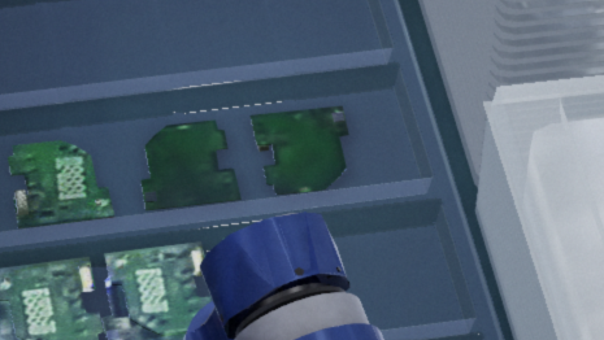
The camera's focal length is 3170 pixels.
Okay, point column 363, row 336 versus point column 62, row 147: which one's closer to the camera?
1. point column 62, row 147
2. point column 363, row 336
2. point column 363, row 336
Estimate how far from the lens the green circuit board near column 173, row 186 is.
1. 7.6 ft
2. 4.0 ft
1. 7.6 ft
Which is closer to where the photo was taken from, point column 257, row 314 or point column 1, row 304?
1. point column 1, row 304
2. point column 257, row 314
2. point column 257, row 314
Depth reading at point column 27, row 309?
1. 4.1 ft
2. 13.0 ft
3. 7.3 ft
3. 7.3 ft
